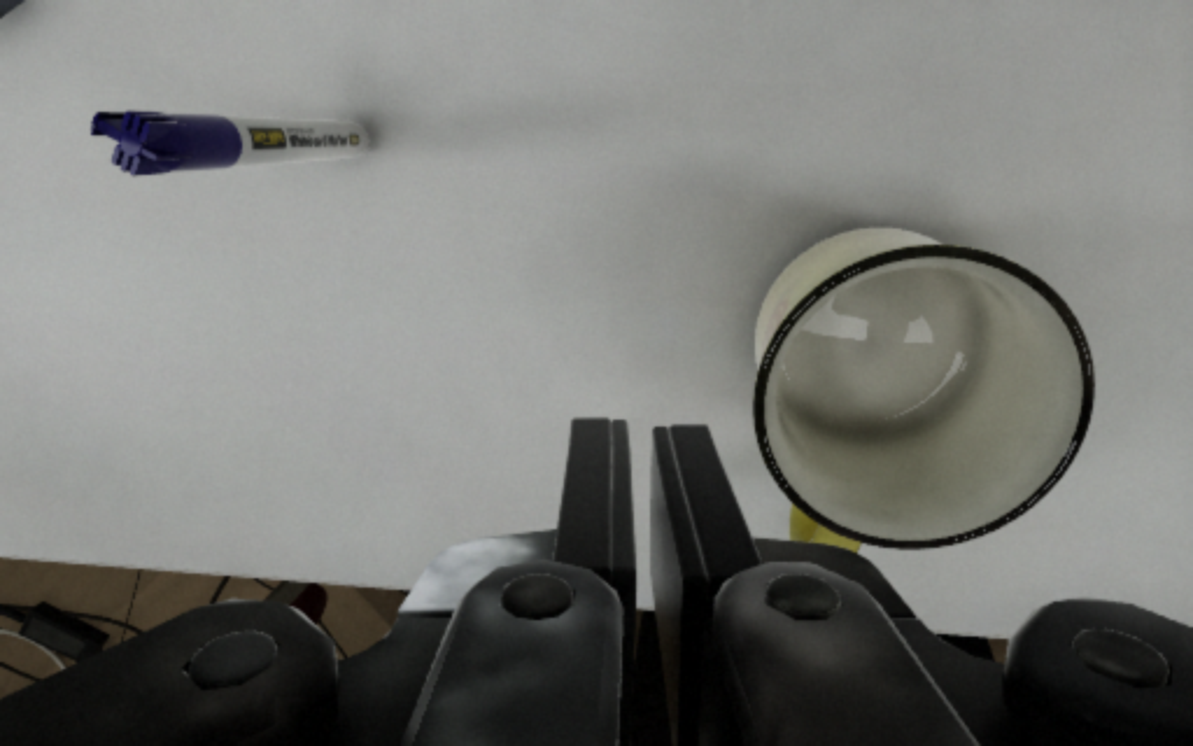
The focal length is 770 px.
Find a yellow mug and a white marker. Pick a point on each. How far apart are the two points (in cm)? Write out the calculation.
Yellow mug: at (968, 350), depth ≈ 29.9 cm
White marker: at (322, 145), depth ≈ 27.9 cm
Offset in the image plane ≈ 25.4 cm
Depth offset = 29.9 − 27.9 = 2.0 cm
Distance = √(offset in the image plane² + depth offset²) = √(25.4² + 2.0²) = 25.5 cm
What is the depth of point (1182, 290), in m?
0.29
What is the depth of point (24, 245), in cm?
35.8
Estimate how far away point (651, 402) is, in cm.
33.6
